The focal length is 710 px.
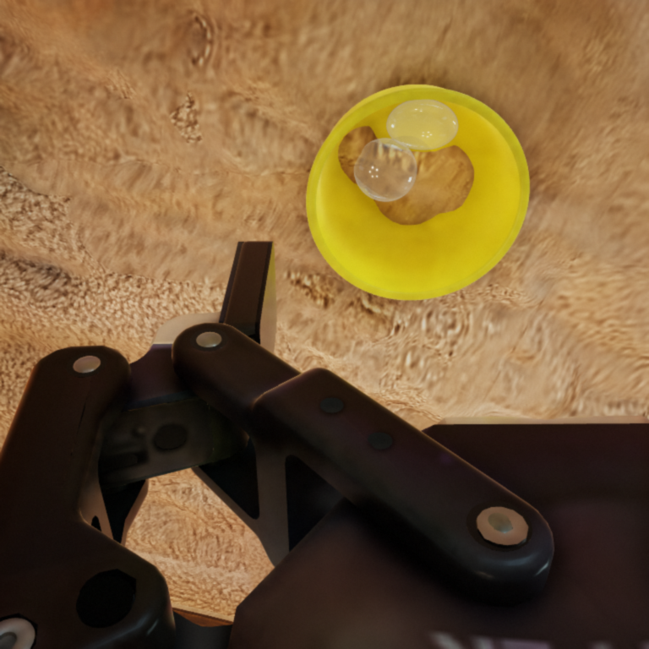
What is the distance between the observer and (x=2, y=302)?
0.776 ft

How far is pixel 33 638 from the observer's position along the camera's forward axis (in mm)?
69

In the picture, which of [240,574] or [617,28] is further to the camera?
[240,574]

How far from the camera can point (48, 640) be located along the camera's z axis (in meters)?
0.069

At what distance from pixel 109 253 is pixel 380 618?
18.5 cm

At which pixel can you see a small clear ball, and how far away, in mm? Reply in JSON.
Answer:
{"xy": [383, 160], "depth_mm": 210}

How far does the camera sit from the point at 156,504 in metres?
0.294

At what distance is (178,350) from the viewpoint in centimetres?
11.2

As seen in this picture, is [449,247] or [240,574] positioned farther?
[240,574]

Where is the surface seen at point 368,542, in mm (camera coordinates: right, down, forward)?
(5, 25, 81)

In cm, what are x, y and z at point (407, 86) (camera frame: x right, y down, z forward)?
(2.2, -6.3, 18.8)

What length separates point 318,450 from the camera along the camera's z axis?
87 millimetres

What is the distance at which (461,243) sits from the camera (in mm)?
216

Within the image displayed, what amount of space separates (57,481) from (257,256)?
0.069m

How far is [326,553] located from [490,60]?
0.168m

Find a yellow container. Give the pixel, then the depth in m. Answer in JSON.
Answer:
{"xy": [443, 259], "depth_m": 0.215}

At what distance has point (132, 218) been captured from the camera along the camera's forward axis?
0.747ft

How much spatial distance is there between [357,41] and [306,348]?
100mm

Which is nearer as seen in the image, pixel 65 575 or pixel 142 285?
pixel 65 575
